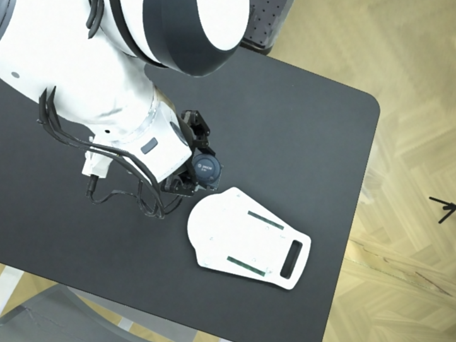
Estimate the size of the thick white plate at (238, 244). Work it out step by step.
Actual span ≈ 28.1 cm
Opposite edges: (188, 219), (308, 251)
Span in pixels = √((308 - 188)² + (251 - 219)²) = 124 px
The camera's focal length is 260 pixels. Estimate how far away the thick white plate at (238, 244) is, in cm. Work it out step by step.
Depth = focal length · actual span / span in pixels = 260 · 28.1 / 124 = 58.9 cm
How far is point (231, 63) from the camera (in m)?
0.662
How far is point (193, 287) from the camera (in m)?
0.572
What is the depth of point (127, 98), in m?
0.252
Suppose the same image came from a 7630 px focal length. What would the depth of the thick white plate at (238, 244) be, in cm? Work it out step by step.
Depth = focal length · actual span / span in pixels = 7630 · 28.1 / 124 = 1729.1 cm
